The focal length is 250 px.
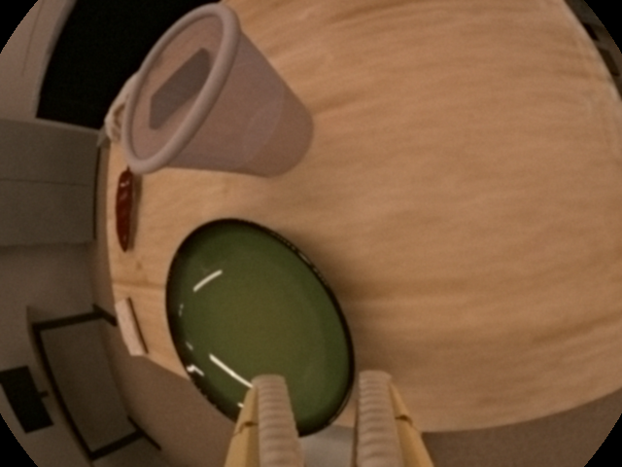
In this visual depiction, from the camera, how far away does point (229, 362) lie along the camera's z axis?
22.6 cm

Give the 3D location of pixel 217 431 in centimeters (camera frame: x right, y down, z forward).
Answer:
(-48.2, 101.6, 92.2)

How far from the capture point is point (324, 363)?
17.9cm

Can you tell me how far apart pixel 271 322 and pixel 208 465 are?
5.886 ft

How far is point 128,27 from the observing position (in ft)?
1.701

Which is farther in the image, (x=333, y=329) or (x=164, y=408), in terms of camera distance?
(x=164, y=408)

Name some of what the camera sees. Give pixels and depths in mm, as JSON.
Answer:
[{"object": "flat rectangular slab", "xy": [132, 325], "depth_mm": 327}, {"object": "translucent plastic cup", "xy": [184, 125], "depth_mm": 87}, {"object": "red pepper", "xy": [125, 231], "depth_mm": 309}, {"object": "green dish", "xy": [273, 315], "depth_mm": 205}]

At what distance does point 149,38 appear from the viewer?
620 mm

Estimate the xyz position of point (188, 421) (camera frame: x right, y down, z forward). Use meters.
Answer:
(-0.727, 1.111, 1.038)

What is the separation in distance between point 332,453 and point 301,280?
0.452 meters

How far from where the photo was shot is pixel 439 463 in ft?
1.613

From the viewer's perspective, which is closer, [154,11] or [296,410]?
[296,410]

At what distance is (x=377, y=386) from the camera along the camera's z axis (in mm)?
87

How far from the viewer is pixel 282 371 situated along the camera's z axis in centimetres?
20.3

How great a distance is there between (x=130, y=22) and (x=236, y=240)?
103.9 cm

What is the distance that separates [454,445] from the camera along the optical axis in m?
0.481

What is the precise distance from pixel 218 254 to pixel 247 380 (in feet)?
0.435
